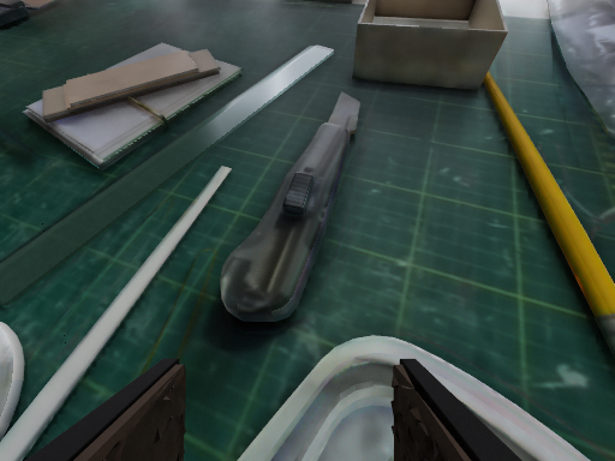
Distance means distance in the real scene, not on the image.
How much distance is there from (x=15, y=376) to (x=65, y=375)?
1.9 centimetres

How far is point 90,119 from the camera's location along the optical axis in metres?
0.200

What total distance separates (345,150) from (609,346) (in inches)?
5.87

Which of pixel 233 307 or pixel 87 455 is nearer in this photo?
pixel 87 455

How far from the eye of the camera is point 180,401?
61 mm

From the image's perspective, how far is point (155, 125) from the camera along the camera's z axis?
0.636 ft

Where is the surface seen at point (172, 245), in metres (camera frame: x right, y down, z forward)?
(-0.074, 0.008, 0.140)

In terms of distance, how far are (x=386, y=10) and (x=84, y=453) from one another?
1.277ft

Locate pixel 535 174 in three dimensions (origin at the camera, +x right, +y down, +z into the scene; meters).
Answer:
(0.132, -0.032, 0.148)

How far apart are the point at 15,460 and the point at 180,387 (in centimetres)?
9.7

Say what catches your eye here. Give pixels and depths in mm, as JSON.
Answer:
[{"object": "yellow paintbrush", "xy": [586, 271], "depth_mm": 115}, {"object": "long thin white strip", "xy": [57, 385], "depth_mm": 107}, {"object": "ruler", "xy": [46, 249], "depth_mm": 142}]

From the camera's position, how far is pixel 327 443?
0.303ft

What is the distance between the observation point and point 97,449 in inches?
1.47

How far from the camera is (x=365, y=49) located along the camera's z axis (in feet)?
0.674

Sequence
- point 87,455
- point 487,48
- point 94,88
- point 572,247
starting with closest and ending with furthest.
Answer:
point 87,455 < point 572,247 < point 487,48 < point 94,88

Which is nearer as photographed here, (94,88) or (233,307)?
(233,307)

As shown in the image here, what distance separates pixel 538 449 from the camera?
0.084 meters

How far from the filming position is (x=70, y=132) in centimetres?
19.1
